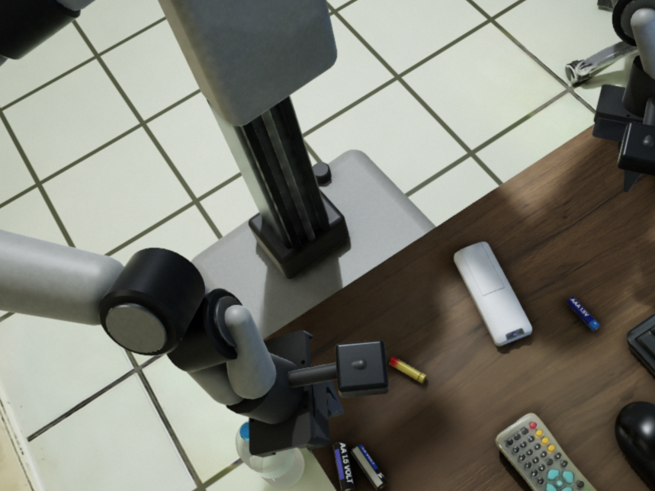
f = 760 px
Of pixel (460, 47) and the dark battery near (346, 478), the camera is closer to the dark battery near (346, 478).
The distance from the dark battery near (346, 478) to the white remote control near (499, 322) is 237 mm.
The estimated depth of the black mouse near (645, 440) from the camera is 751 mm.
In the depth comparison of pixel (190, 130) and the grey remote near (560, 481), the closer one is the grey remote near (560, 481).
